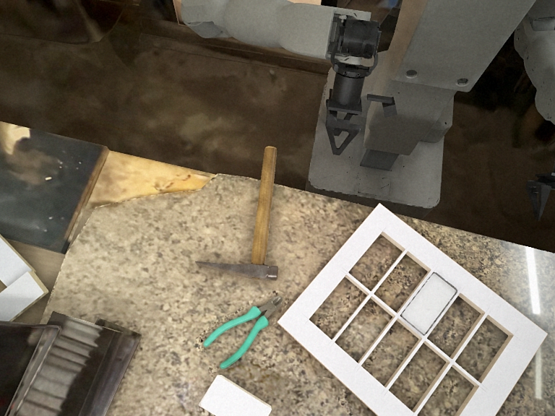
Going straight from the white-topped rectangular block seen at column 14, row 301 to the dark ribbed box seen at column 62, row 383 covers 7.5in.
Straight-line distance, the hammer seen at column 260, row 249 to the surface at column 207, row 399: 10.4in.
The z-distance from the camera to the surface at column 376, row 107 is 51.8in.
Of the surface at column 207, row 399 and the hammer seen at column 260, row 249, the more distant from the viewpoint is the hammer seen at column 260, row 249.
